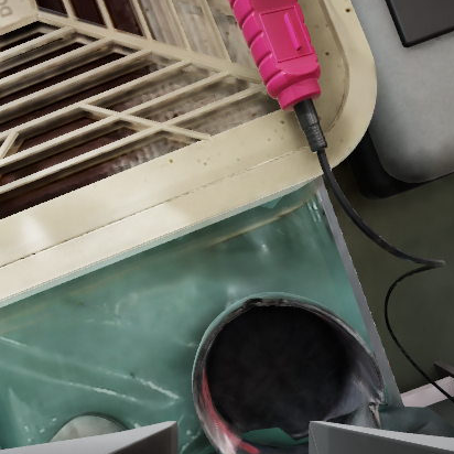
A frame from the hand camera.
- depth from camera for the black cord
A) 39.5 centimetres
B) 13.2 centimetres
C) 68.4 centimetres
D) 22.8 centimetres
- B
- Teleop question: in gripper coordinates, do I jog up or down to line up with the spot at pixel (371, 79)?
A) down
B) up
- B
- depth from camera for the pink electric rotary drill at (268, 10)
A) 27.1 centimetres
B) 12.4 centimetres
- B
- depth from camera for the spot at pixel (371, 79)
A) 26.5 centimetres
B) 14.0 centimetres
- B
